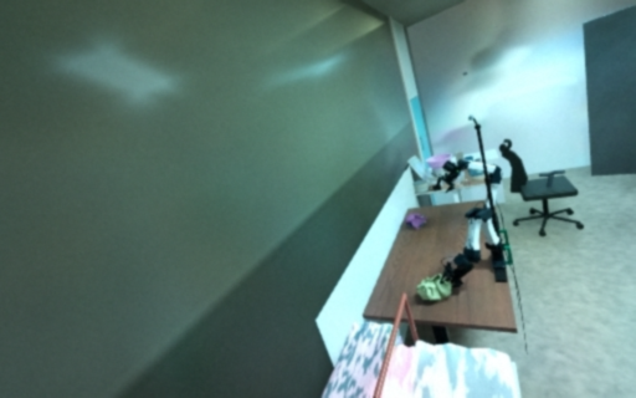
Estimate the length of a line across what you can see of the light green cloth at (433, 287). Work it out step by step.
Actual size ≈ 19.5 cm
Edges: (417, 292), (450, 283)
Size in the image = √((450 − 417)² + (292 − 283)²) = 34 px
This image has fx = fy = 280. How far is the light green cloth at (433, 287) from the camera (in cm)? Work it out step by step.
Depth = focal length × actual size ÷ size in the image = 280 × 19.5 ÷ 34 = 160.6 cm
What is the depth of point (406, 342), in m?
2.34
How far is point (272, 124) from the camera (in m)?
1.26
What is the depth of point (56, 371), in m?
0.56
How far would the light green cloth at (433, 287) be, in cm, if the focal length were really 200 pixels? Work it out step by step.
Depth = focal length × actual size ÷ size in the image = 200 × 19.5 ÷ 34 = 114.7 cm
